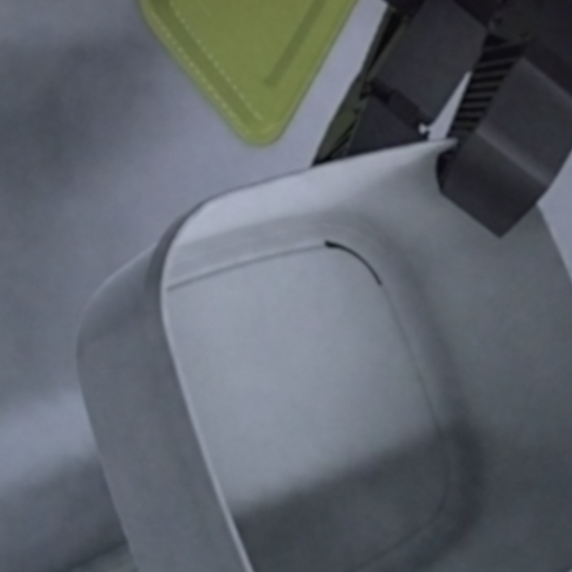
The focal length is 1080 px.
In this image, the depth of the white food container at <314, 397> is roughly 31.4 cm.
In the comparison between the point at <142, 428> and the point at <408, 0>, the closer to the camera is the point at <142, 428>.
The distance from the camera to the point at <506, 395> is 32.4 cm.
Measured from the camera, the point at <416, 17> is 36.5 cm away.
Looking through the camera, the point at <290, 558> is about 29.8 cm away.
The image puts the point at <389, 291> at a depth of 33.9 cm.
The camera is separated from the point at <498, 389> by 32.6 cm.
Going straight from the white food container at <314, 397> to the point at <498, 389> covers 5.5 cm.
